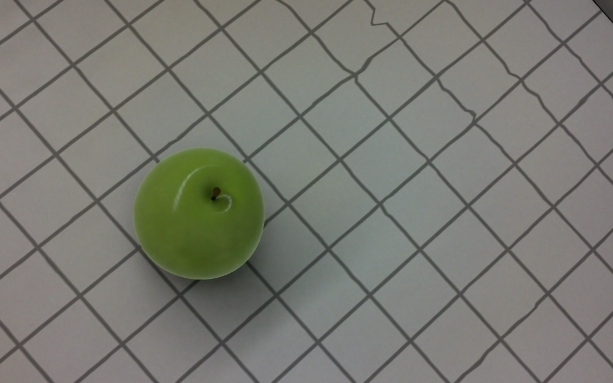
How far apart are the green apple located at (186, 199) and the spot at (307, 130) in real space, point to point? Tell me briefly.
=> About 14.0 cm apart.
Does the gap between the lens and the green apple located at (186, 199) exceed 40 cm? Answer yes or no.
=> Yes
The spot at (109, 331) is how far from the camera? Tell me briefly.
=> 82.9 cm or so.
